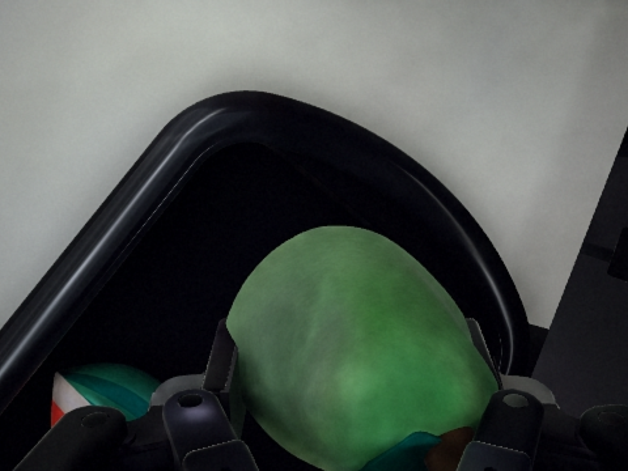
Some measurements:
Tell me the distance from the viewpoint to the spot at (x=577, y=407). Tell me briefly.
Estimated at 1228 millimetres.
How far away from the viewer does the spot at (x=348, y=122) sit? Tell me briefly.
Somewhere near 233 millimetres.
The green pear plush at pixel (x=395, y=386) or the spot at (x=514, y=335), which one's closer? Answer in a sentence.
Pretty sure it's the green pear plush at pixel (x=395, y=386).
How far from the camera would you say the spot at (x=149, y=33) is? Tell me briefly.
Roughly 242 millimetres.
